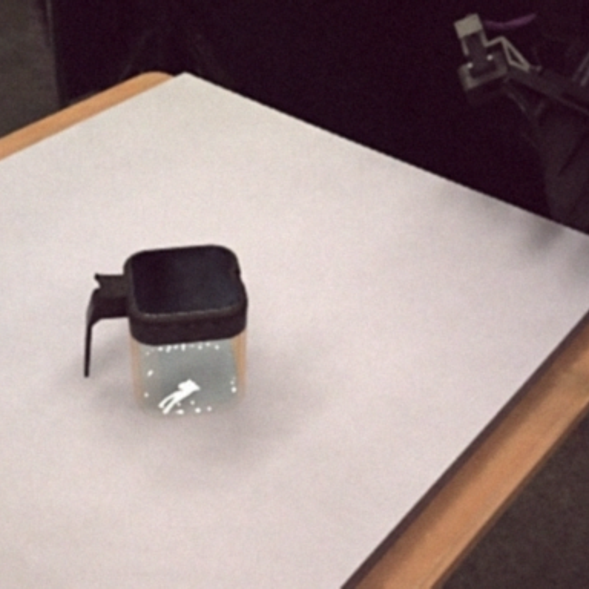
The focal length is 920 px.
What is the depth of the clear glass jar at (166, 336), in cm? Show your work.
Physical size: about 11.2 cm
Edges: (166, 248), (166, 418)
Size in pixels = 418 - 248 = 170 px
Depth = focal length * physical size / size in pixels = 920 * 11.2 / 170 = 60.6 cm
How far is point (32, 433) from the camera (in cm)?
60.4
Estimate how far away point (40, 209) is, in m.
0.81
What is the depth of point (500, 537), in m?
1.34
